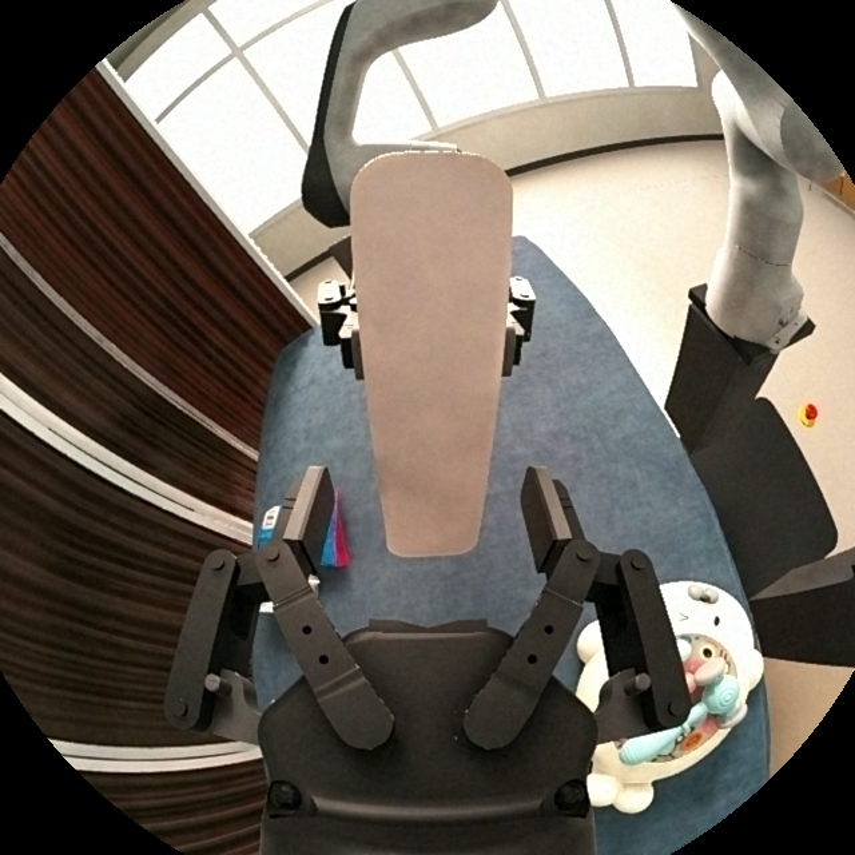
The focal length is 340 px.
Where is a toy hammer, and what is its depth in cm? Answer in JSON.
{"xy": [712, 675], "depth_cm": 15.6}
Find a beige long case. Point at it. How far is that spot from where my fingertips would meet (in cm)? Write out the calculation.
Where the fingertips would meet: at (427, 476), depth ~ 13.7 cm
Beige long case: at (432, 402), depth ~ 13.3 cm
Forward = object depth - fingertip depth = 13.3 - 13.7 = -0.4 cm
Right of the fingertips ~ 0.2 cm
Down from the fingertips ~ -3.0 cm
Distance = sqrt(forward**2 + right**2 + down**2) = sqrt((-0.4)**2 + 0.2**2 + (-3.0)**2) = 3.0 cm
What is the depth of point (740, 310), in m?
0.318
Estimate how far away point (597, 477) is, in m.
0.376
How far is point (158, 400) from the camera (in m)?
0.728
